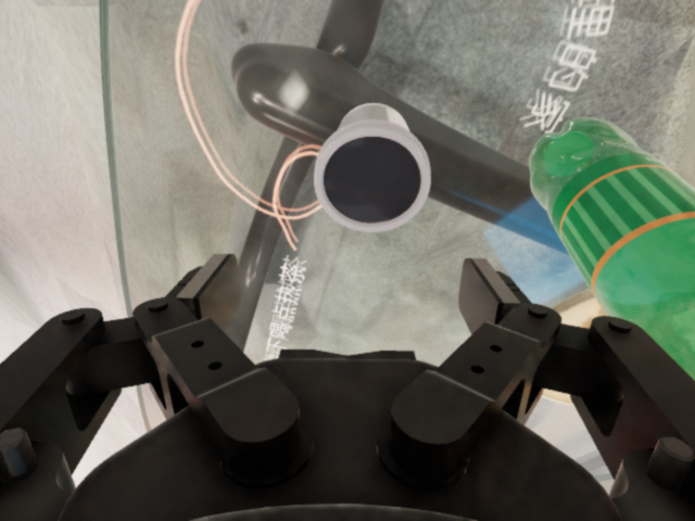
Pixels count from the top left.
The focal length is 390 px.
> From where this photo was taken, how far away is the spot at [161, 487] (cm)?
5.8
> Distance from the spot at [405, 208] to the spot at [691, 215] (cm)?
13.7
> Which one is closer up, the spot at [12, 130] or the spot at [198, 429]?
spot at [198, 429]
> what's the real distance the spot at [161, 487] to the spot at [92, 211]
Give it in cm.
90.8
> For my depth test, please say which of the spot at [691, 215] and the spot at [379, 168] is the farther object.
spot at [379, 168]
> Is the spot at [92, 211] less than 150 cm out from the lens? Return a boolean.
true
